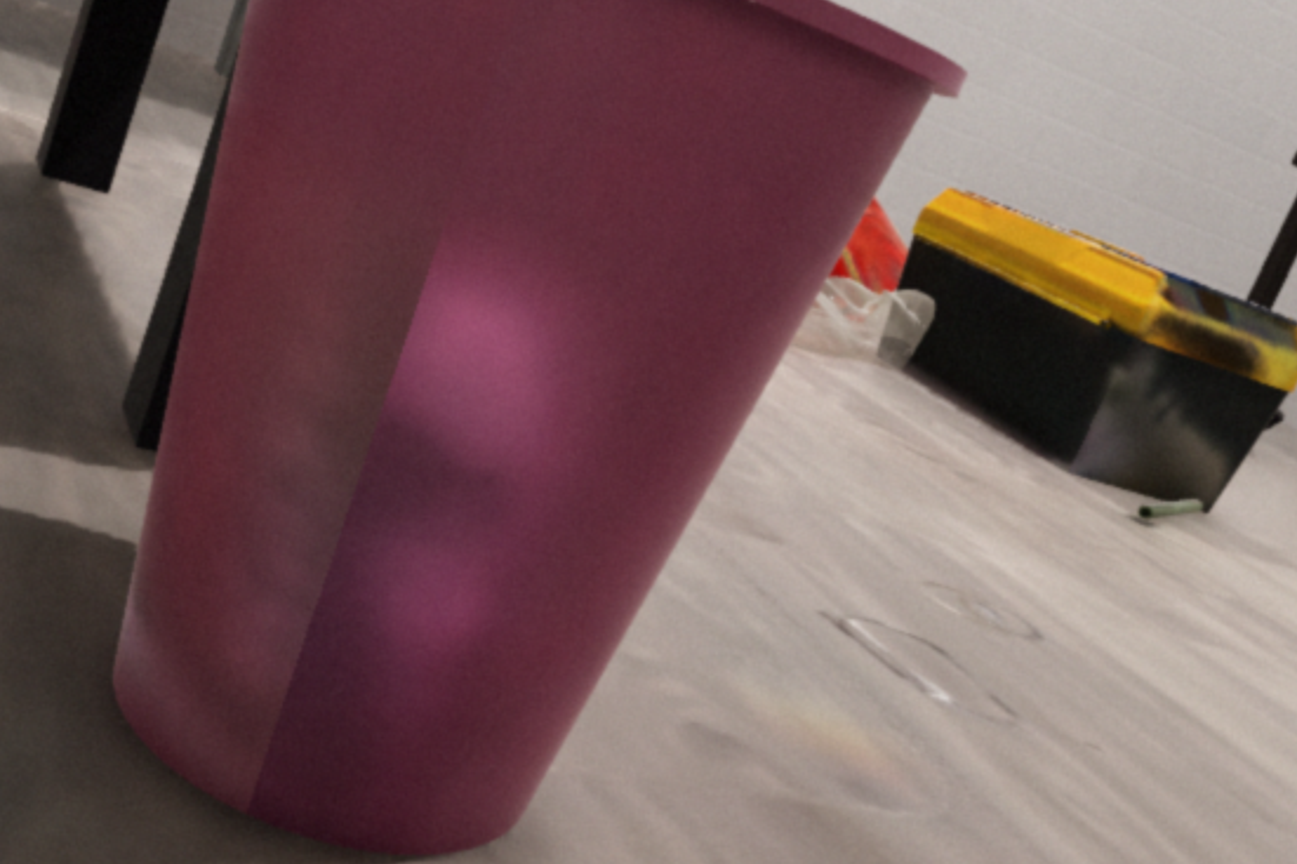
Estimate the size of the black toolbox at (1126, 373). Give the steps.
Real size: about 38.8 cm
Edge pixels: (899, 279), (1263, 430)
Apparent size = sqrt((1263 - 899)^2 + (430 - 279)^2) = 394 px
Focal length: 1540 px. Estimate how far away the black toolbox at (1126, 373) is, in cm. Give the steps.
Depth = focal length * real size / apparent size = 1540 * 38.8 / 394 = 151.7 cm
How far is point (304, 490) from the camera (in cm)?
36.5
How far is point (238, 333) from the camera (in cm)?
37.1
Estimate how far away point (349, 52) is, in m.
0.341
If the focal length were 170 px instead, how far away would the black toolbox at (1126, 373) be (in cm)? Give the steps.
Depth = focal length * real size / apparent size = 170 * 38.8 / 394 = 16.7 cm
